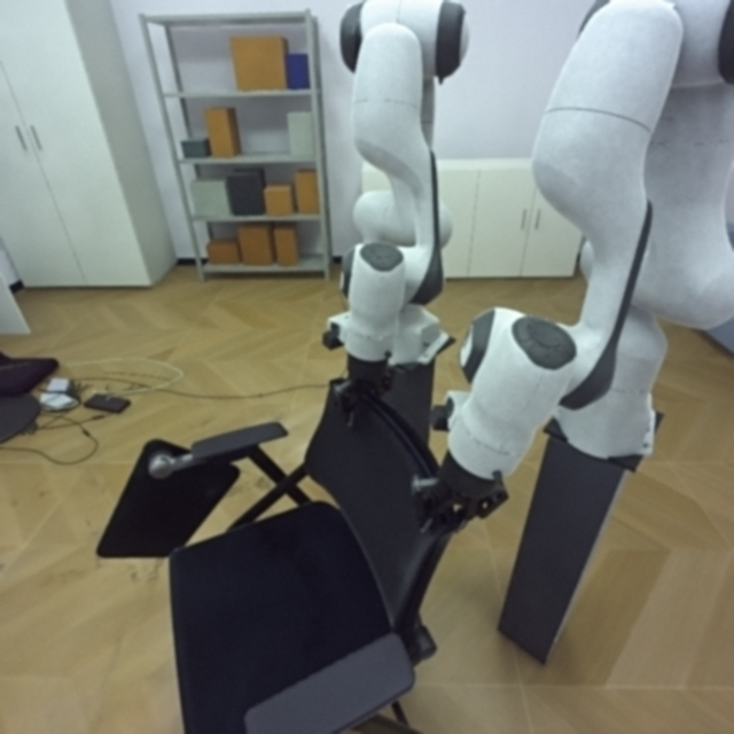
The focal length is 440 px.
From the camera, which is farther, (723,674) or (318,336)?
(318,336)

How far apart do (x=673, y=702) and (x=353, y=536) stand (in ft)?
3.073

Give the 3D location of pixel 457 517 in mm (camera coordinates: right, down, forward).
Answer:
(131, 220, 645)

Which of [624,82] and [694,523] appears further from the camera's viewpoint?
[694,523]

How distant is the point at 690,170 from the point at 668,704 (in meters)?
1.276

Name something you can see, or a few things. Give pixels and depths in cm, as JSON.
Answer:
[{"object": "power brick", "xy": [98, 404], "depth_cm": 217.4}, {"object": "black chair", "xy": [344, 615], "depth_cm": 84.0}]

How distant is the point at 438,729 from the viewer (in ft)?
3.538

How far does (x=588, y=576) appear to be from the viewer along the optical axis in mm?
1402

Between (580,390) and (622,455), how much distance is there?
0.391 m

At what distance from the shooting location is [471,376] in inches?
20.48

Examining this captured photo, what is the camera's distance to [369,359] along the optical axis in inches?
29.25

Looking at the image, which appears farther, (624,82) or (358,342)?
(358,342)

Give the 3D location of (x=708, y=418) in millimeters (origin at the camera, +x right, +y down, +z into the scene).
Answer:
(1568, 235, 2035)

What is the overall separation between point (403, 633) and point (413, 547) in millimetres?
131

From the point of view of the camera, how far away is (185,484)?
102.4cm

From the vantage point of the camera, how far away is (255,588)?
890 mm

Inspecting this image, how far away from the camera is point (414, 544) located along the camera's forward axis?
2.217 ft

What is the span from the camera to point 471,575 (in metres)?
1.413
